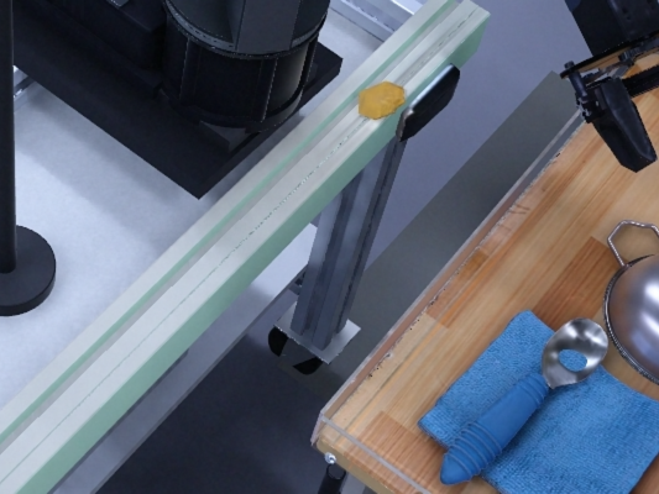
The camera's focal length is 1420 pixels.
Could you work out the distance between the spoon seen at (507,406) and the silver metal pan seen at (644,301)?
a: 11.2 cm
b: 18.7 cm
a
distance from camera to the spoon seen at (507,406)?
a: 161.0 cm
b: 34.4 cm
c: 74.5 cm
c
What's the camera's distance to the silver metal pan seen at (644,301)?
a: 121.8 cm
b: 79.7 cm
b
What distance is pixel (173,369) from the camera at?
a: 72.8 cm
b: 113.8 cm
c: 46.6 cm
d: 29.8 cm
b
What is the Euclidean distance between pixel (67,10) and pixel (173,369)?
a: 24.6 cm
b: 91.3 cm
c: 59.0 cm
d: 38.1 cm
d
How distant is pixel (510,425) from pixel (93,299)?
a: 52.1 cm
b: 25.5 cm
b
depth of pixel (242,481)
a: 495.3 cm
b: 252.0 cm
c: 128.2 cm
c
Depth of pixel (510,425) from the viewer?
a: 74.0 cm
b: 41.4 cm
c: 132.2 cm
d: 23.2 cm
a
